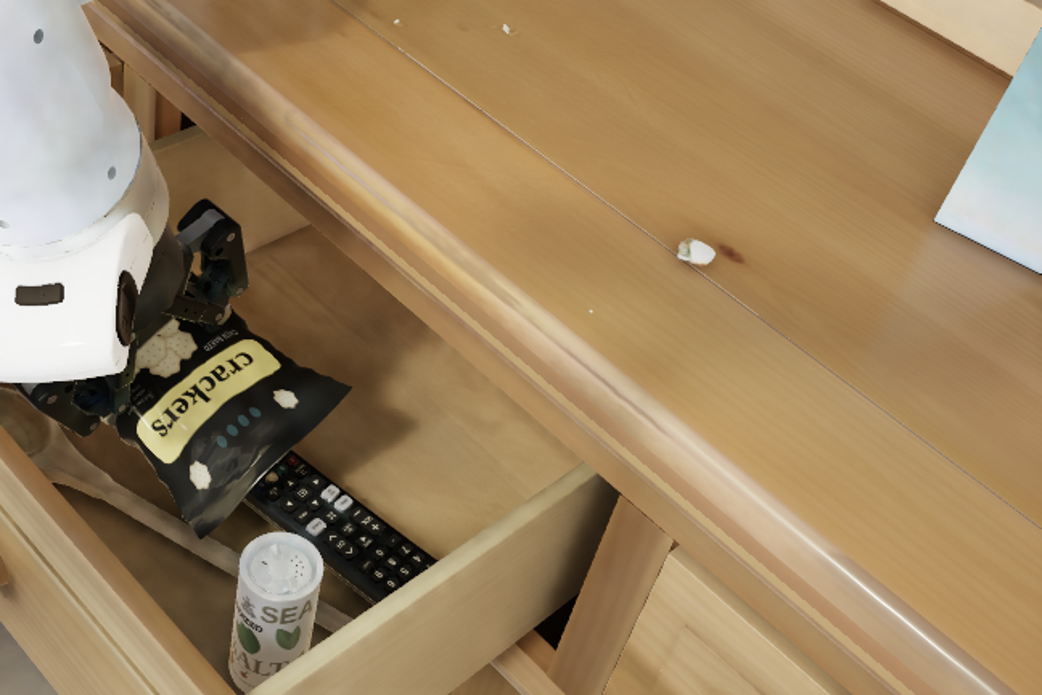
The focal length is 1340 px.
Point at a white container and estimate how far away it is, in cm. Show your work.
Position in the image: (287, 575)
Edges: (234, 609), (314, 618)
Apparent size = √((314 − 234)² + (618 − 609)²) = 81 px
Real size ≈ 3.9 cm
Depth = focal length × real size / apparent size = 1340 × 3.9 / 81 = 64.5 cm
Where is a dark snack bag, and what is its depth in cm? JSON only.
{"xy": [195, 430], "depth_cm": 72.8}
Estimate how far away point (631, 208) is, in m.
0.630
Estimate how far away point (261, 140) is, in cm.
66.3
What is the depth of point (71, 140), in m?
0.519
